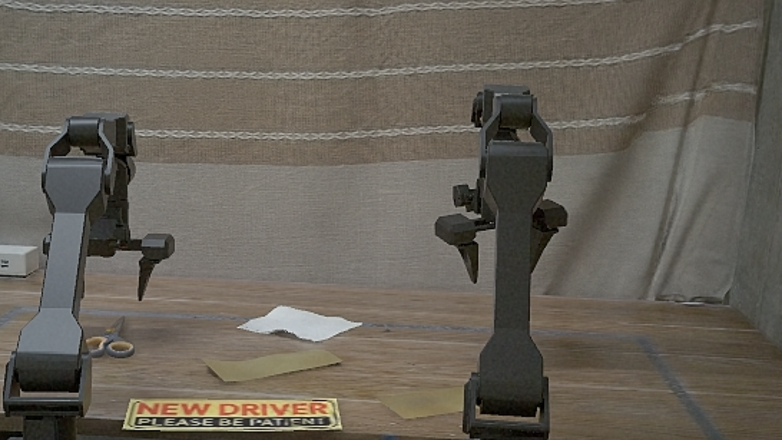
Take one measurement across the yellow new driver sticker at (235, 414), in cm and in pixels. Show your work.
True span ≈ 26.5 cm
Edges: (126, 416), (339, 414)
Span in pixels = √((339 - 126)² + (416 - 414)²) = 213 px
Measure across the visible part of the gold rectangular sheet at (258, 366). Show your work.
True span ≈ 19.2 cm
Edges: (213, 370), (340, 359)
Span in pixels = √((340 - 213)² + (370 - 359)²) = 127 px
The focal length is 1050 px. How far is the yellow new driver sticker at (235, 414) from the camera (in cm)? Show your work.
Depth = focal length × true span / span in pixels = 1050 × 26.5 / 213 = 130.6 cm
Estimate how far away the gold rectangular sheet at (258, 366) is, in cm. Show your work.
Depth = focal length × true span / span in pixels = 1050 × 19.2 / 127 = 158.7 cm
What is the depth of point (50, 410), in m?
1.134
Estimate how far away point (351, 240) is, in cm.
199.4
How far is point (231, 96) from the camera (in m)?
1.929
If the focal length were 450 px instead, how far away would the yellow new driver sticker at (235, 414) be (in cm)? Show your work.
Depth = focal length × true span / span in pixels = 450 × 26.5 / 213 = 56.0 cm
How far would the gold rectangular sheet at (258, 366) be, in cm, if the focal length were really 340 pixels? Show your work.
Depth = focal length × true span / span in pixels = 340 × 19.2 / 127 = 51.4 cm
